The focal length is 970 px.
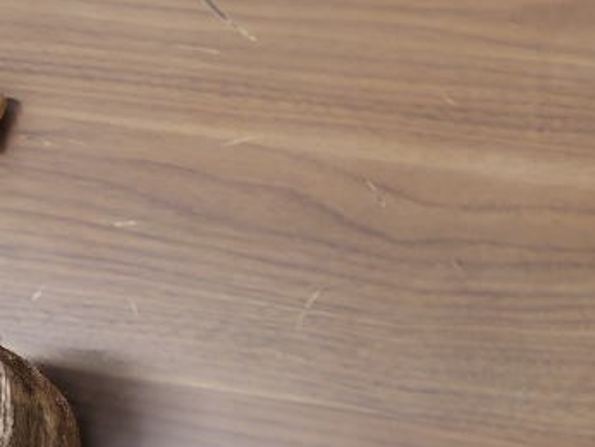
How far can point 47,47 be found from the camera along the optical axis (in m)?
0.428

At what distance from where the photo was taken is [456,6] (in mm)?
440

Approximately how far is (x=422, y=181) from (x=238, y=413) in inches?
4.89

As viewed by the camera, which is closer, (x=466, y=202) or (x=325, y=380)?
(x=325, y=380)

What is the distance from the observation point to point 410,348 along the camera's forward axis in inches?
15.45

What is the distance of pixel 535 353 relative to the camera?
39.4cm

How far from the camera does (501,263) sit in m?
0.404

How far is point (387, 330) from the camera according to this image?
0.394 m

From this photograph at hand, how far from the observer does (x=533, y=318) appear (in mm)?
398

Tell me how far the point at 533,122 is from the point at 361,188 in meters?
0.080

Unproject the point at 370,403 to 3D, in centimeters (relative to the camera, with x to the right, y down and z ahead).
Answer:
(2.9, 7.1, 38.5)

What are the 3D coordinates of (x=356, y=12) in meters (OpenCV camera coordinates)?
(0.026, -0.093, 0.438)

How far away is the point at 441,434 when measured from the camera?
15.06 inches

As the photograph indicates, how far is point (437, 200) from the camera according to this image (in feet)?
1.352

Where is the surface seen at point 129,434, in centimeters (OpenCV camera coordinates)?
(-6.6, 8.3, 37.8)

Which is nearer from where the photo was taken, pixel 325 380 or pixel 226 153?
pixel 325 380

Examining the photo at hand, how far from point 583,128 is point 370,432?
0.525 feet

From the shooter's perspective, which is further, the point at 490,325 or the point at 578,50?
the point at 578,50

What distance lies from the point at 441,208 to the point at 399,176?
22 mm

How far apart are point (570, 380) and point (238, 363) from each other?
13.2 centimetres
